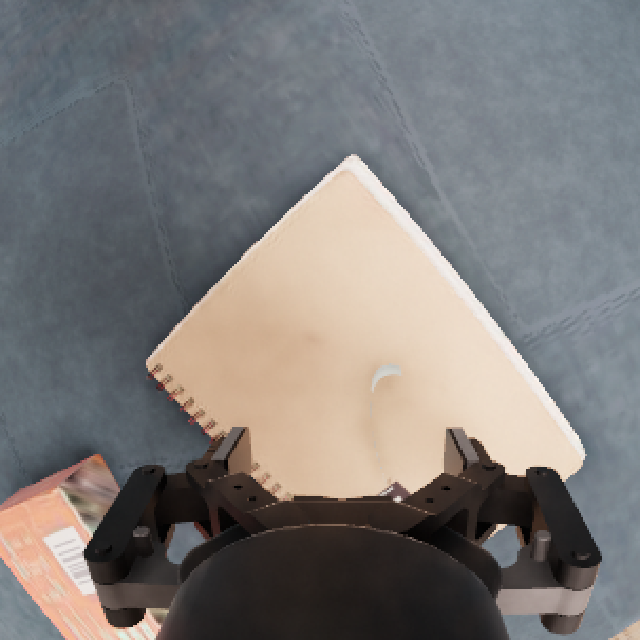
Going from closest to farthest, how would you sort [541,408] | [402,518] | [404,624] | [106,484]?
1. [404,624]
2. [402,518]
3. [541,408]
4. [106,484]

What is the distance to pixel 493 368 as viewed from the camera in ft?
0.77

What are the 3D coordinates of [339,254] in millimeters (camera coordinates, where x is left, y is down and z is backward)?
(-9, -32, -231)

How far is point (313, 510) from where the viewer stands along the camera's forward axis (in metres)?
0.13

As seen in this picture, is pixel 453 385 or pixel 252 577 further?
pixel 453 385

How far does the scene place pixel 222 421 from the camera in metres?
0.25

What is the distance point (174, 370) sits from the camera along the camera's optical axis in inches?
9.70

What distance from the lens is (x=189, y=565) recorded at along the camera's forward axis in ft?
0.35

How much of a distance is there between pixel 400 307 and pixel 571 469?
0.14 m

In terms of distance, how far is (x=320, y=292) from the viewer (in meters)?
0.23

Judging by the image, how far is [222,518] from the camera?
13.7 centimetres

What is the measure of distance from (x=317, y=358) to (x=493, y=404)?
0.10 metres

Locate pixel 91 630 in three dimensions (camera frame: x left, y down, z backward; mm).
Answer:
(155, 196, -240)

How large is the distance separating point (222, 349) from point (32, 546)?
6.85 inches

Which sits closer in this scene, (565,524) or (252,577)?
(252,577)

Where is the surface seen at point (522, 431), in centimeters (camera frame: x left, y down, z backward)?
(-11.0, 6.0, -23.7)

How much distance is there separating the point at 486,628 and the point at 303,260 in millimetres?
191

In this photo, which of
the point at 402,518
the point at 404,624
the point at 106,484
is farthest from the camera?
the point at 106,484

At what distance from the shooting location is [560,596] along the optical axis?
95 mm

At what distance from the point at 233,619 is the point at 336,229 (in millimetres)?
193

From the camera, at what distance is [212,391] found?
0.809 feet

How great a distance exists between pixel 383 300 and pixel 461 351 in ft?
0.16

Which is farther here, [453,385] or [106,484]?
[106,484]
